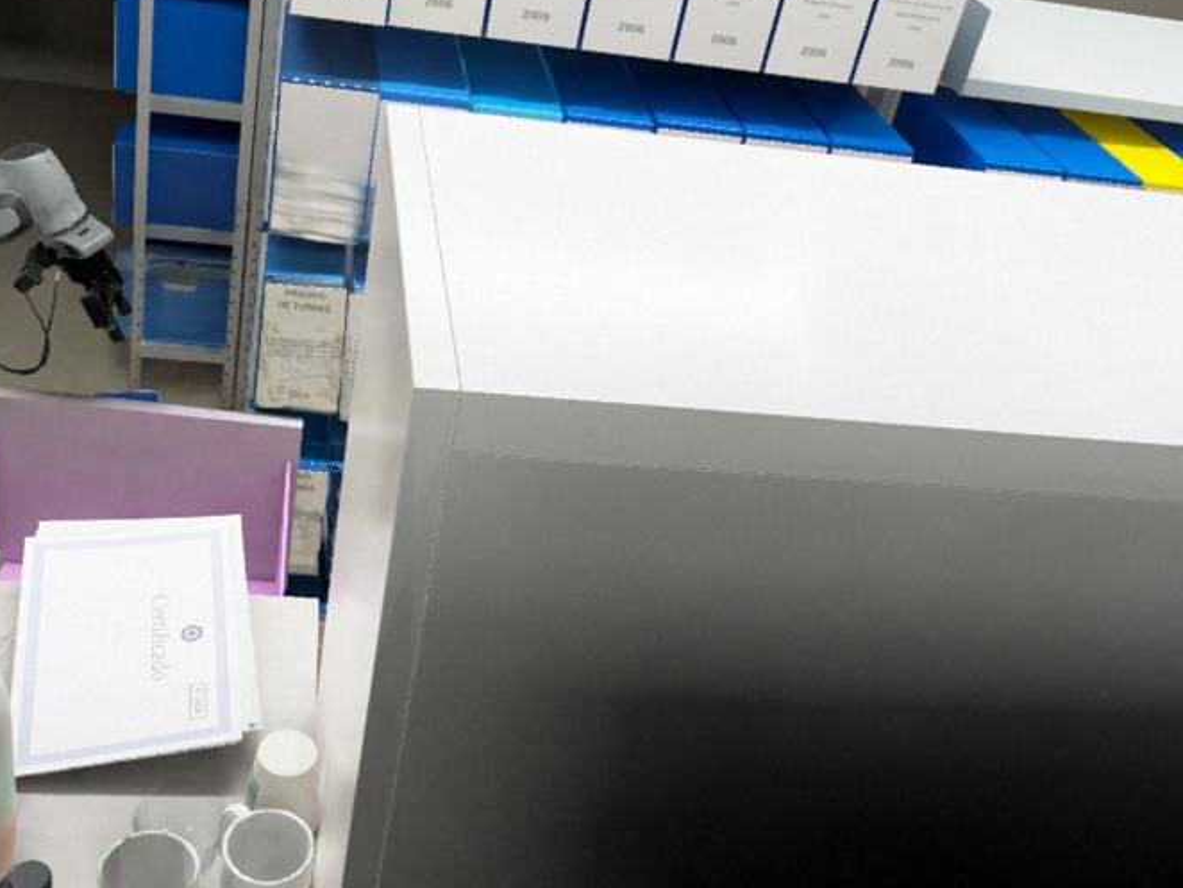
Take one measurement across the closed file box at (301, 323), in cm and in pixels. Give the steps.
Actual size: about 13.2 cm
Edges: (259, 320), (344, 328)
Apparent size = sqrt((344 - 259)^2 + (328 - 320)^2) = 85 px
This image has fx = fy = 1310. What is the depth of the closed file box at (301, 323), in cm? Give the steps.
Depth = focal length * actual size / apparent size = 1310 * 13.2 / 85 = 203.4 cm
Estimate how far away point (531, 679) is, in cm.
79.1
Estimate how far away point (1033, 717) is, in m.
0.86
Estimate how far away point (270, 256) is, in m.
2.05
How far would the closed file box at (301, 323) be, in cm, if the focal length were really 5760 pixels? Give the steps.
Depth = focal length * actual size / apparent size = 5760 * 13.2 / 85 = 894.5 cm
